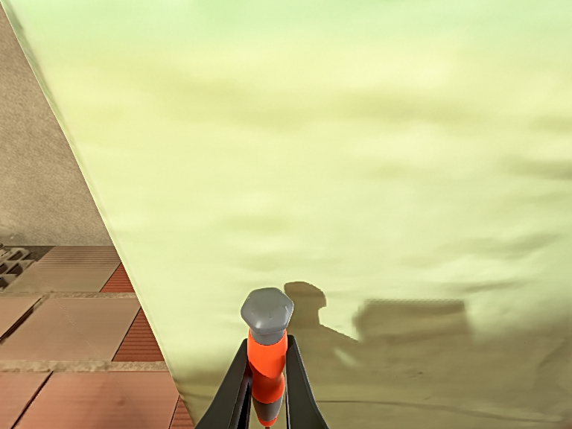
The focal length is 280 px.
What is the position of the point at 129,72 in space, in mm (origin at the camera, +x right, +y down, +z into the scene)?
(-43, -40, 77)

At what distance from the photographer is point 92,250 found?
40.47 inches

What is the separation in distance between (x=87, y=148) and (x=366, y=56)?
89 mm

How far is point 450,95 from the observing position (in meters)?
0.080

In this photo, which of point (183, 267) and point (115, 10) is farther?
point (183, 267)

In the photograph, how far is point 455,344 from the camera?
14.5 centimetres

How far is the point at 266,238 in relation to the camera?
0.354 feet

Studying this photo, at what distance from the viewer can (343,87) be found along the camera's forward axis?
7.9cm

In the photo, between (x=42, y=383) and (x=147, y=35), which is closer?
(x=147, y=35)

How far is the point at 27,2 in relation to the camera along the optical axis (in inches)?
2.71

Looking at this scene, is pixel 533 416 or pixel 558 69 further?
pixel 533 416

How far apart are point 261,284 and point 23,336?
95.9cm

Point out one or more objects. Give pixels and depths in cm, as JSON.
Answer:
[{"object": "orange screwdriver", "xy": [266, 358], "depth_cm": 9.4}]

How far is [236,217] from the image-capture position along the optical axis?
103 millimetres

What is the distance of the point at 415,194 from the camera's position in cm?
9.8

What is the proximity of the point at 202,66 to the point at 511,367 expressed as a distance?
8.35 inches

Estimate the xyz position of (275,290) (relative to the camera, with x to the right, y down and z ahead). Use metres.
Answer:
(-0.004, 0.026, 0.093)

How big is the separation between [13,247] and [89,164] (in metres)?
1.357
